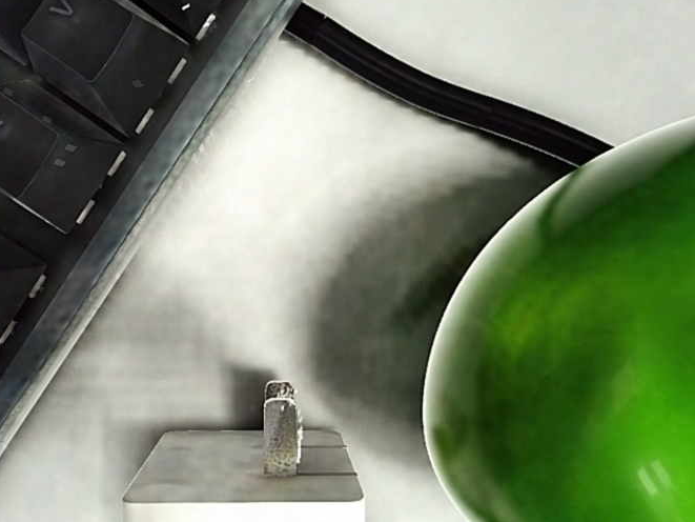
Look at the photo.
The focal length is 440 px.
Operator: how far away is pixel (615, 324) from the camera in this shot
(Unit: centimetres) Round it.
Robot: 5
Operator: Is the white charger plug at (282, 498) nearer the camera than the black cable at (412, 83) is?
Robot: yes
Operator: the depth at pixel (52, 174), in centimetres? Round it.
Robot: 6
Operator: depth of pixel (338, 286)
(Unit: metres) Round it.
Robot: 0.11
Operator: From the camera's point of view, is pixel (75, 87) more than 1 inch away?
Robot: yes
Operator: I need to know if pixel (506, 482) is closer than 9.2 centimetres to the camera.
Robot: yes
